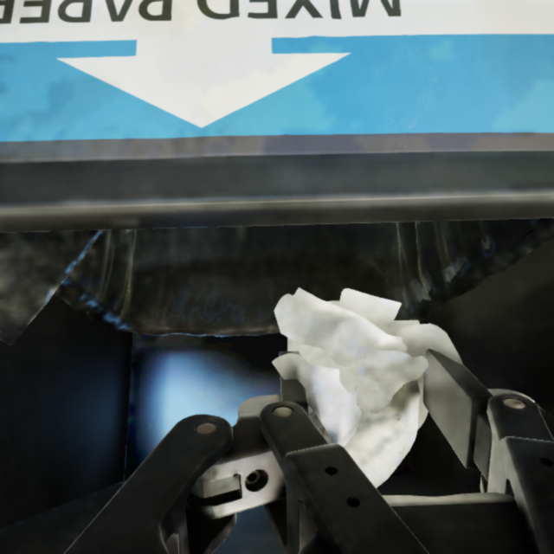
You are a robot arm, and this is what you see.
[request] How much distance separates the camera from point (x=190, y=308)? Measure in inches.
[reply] 21.9 inches
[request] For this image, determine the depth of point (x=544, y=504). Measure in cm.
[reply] 8.0 centimetres
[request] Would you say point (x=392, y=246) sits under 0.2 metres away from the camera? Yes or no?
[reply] no
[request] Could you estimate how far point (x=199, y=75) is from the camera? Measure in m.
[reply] 0.160 metres
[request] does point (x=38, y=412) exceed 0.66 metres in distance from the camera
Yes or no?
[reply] no
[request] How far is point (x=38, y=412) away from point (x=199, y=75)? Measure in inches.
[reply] 15.8 inches
